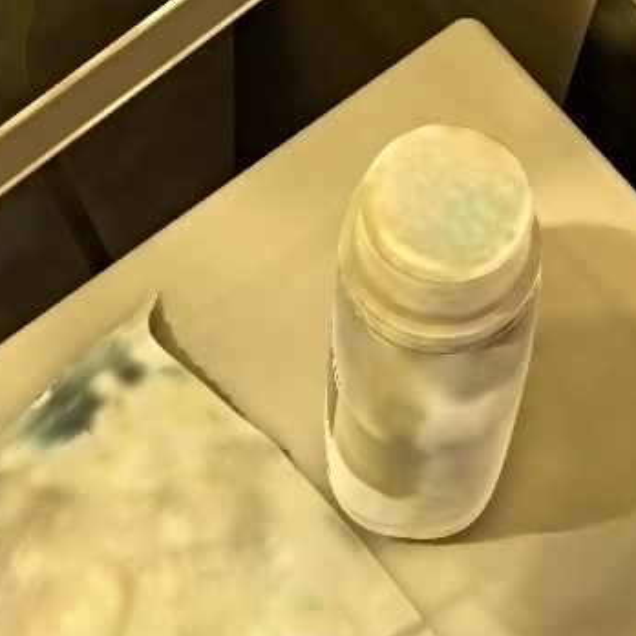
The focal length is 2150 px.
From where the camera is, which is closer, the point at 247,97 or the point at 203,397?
the point at 203,397

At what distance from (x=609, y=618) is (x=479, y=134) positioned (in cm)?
25.9

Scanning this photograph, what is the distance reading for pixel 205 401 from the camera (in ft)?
3.008

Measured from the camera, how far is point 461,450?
796mm

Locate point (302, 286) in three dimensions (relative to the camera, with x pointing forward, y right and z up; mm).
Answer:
(958, -7, 14)

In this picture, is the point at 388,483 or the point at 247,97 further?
the point at 247,97

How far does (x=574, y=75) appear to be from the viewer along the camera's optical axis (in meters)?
1.182

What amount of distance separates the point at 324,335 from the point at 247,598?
0.409 feet

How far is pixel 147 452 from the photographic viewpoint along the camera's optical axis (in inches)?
35.84

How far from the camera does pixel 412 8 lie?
130.7 centimetres

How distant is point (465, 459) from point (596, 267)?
0.185 meters

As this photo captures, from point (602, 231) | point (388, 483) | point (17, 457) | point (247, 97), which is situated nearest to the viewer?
point (388, 483)

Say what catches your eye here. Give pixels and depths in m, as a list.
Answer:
- white bottle [423,470]: 0.816 m

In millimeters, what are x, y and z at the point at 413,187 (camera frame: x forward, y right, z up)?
(734, 33, 44)

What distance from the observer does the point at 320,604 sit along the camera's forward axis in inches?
35.46

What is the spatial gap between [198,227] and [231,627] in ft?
0.603

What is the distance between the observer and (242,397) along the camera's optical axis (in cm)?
93.8

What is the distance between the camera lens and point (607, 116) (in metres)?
1.180
